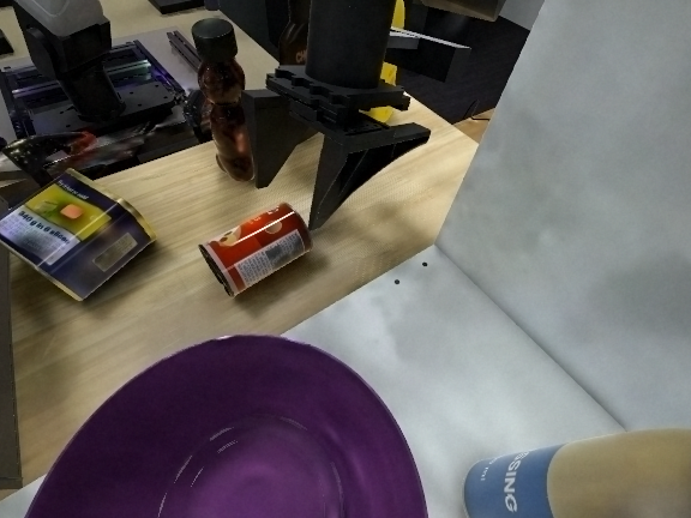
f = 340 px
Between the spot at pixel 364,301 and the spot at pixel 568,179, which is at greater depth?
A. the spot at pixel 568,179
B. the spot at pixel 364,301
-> B
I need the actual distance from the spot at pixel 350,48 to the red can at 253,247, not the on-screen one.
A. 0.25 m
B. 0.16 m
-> B
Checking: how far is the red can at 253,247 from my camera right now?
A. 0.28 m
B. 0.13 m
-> A
